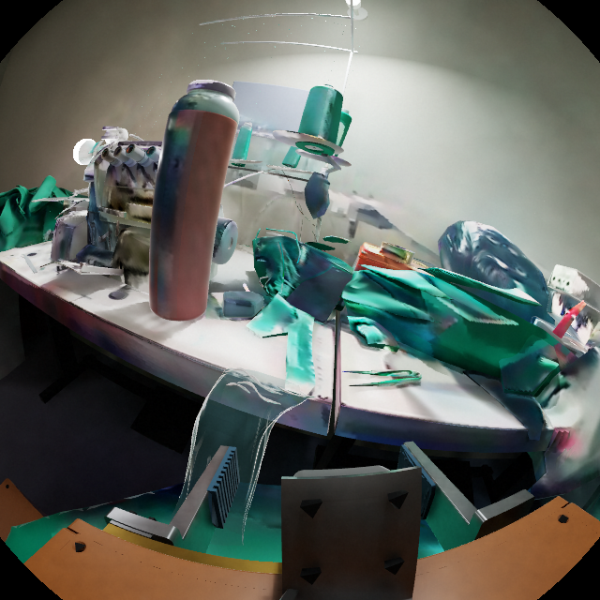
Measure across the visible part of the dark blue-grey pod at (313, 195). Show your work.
Physical size ~ 5.9 cm
Endpoints: (304, 195), (329, 195)
Size in the image = 329 - 304 = 25 px
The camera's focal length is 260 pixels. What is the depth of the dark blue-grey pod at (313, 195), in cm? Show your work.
Depth = focal length * physical size / size in the image = 260 * 5.9 / 25 = 61.4 cm
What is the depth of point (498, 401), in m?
0.289
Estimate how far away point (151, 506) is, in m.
0.210
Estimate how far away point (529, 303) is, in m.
0.334
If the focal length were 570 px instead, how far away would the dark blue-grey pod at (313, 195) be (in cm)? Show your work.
Depth = focal length * physical size / size in the image = 570 * 5.9 / 25 = 134.5 cm
